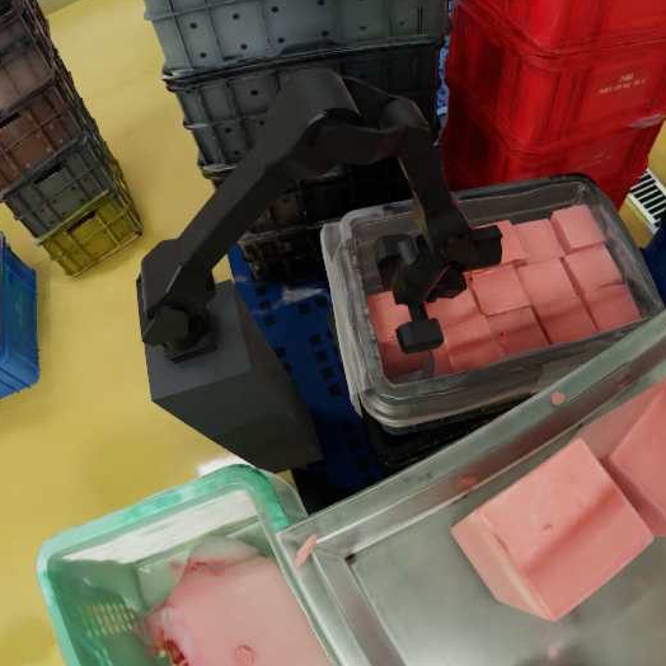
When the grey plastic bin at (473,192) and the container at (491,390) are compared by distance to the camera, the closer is the container.
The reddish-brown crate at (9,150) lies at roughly 115.8 cm from the camera.
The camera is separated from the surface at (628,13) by 61.9 cm.
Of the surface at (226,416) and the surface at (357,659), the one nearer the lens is the surface at (357,659).
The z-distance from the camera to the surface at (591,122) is 86.6 cm.
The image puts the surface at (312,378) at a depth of 127.3 cm.
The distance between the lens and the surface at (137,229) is 169.3 cm.
